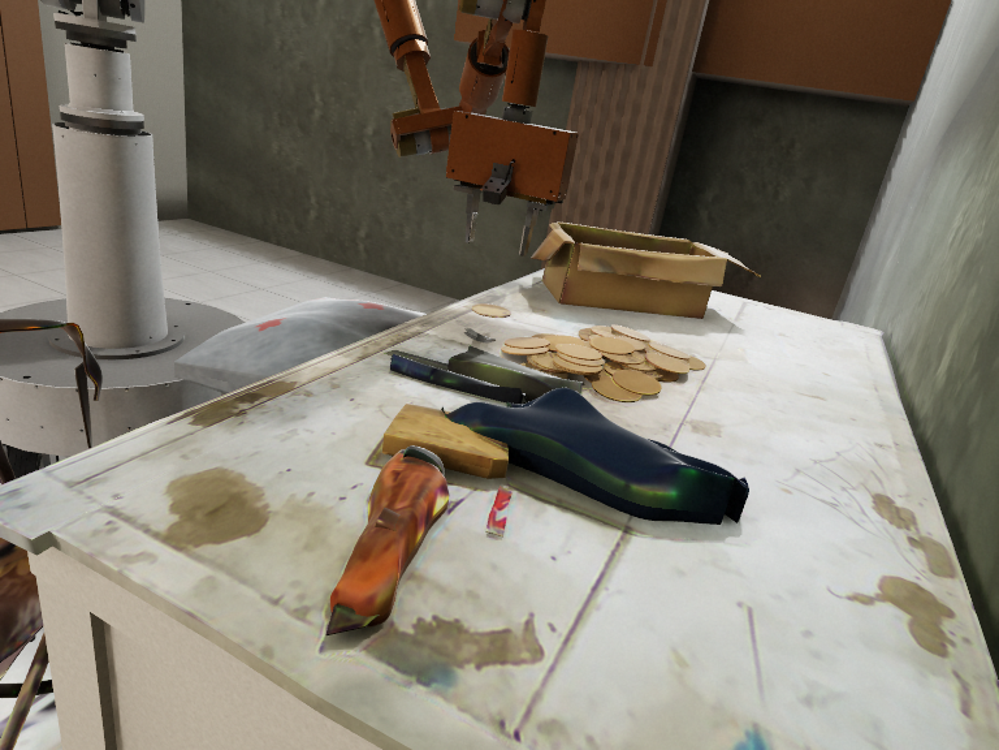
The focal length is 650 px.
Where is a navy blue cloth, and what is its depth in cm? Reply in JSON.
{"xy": [578, 452], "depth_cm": 51.3}
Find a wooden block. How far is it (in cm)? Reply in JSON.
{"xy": [450, 442], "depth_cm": 52.4}
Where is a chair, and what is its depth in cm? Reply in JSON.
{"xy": [89, 362], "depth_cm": 76.5}
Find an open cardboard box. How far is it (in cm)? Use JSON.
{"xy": [653, 285], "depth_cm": 102.8}
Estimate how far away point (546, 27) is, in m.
2.486
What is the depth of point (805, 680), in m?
0.371
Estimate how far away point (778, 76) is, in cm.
219.3
